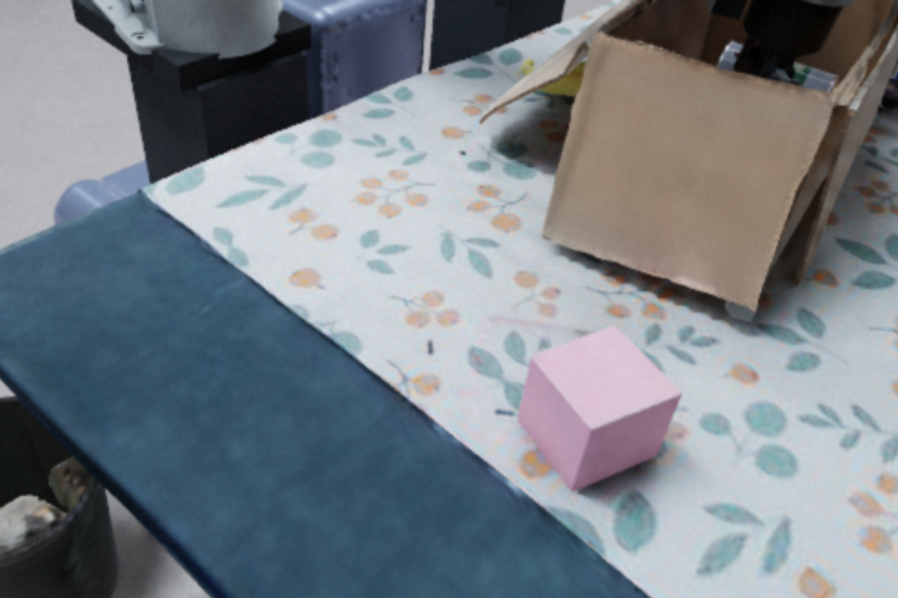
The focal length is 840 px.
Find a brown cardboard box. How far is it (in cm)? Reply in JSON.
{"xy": [673, 140], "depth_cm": 64.7}
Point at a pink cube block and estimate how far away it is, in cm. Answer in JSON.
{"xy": [577, 400], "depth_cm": 50.3}
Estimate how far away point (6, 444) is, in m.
1.185
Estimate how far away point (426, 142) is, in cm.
82.1
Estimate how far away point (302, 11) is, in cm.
102.1
